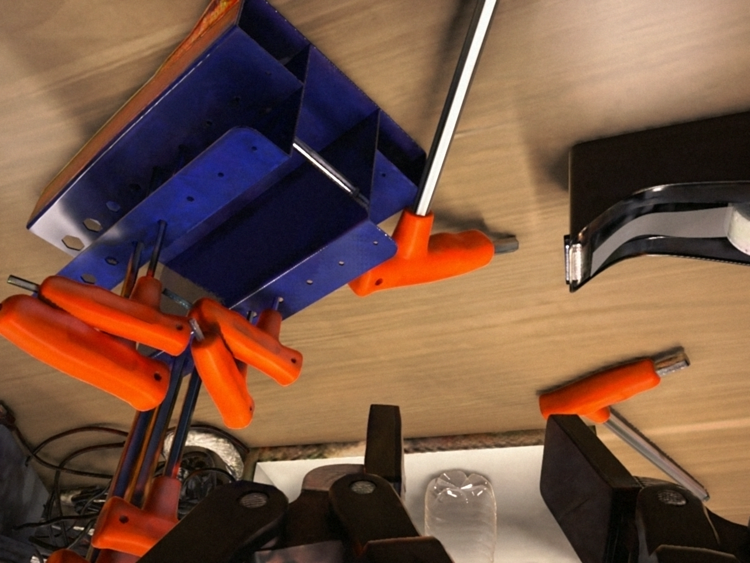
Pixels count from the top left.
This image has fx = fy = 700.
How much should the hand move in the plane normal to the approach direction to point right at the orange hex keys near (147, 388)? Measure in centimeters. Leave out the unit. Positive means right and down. -11.4, +3.1
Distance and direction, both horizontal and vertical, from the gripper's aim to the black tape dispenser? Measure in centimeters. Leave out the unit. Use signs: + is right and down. +12.3, -4.4
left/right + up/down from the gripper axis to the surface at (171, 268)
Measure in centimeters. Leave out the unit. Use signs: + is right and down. -14.6, +1.8
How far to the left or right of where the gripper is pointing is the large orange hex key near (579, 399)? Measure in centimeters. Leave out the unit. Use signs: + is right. +13.5
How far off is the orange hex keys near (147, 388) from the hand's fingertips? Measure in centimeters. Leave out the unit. 16.4
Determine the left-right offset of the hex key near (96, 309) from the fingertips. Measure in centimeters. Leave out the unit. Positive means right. -12.7
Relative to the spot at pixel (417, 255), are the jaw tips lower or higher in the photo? lower
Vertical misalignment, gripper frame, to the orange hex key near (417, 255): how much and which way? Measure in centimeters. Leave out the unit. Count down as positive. -0.7
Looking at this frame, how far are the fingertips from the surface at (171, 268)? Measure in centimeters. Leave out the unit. 31.5
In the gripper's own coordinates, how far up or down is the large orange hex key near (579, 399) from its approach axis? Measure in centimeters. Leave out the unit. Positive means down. +12.8
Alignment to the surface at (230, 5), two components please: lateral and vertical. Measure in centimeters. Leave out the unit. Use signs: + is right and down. -8.2, -12.4
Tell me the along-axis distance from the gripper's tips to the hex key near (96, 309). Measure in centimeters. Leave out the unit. 10.3
